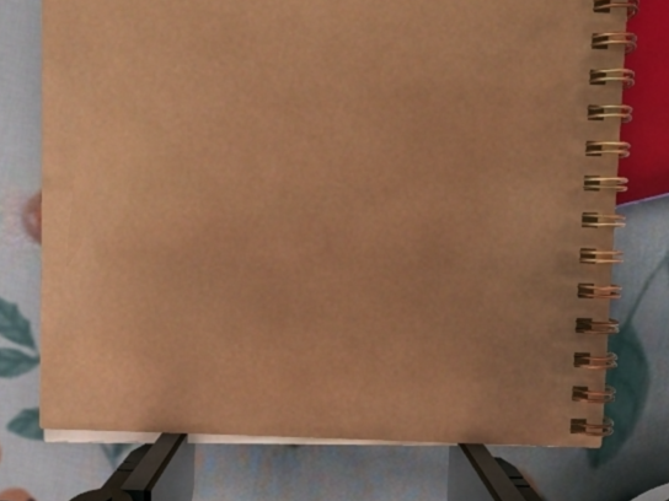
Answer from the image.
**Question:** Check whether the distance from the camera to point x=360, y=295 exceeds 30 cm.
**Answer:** No

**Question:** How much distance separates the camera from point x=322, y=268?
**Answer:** 13.4 cm

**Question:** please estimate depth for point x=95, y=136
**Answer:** 13.1 cm

